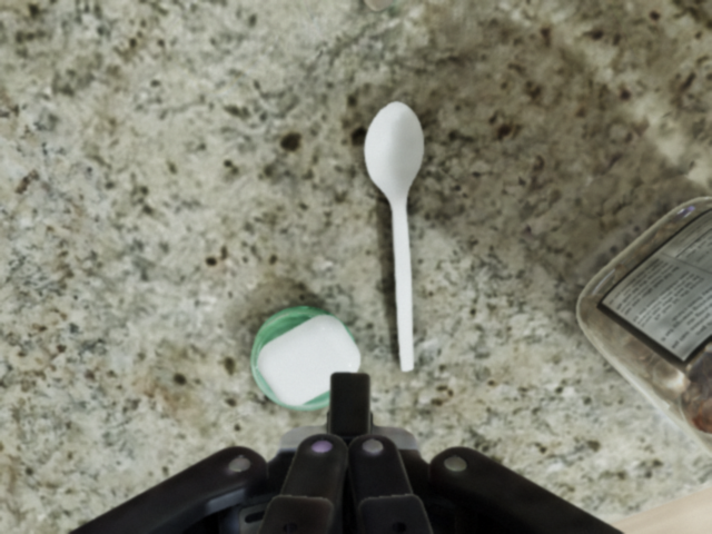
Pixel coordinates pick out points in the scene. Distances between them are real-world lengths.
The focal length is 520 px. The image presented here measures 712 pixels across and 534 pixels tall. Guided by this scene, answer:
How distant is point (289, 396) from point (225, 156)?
0.500 feet

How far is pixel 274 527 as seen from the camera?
0.091 meters

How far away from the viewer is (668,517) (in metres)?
0.479

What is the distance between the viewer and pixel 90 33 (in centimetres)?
30.5

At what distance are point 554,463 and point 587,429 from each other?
34 mm

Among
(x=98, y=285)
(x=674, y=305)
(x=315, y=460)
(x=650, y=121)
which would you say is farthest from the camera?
(x=98, y=285)

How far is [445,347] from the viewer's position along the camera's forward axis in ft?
1.147

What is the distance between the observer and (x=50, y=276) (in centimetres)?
34.2

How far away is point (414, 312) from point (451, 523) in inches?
9.25

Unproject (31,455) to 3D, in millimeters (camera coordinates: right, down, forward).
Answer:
(-233, 136, 376)

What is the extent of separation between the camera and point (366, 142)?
0.990 feet

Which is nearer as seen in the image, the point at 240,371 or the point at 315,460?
the point at 315,460

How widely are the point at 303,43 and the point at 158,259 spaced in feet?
0.532

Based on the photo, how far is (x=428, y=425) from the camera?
0.364 metres

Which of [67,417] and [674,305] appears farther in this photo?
[67,417]

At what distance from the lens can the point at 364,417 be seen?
13.7 cm

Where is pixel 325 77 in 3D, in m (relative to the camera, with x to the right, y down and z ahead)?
(-0.018, -0.112, 0.309)
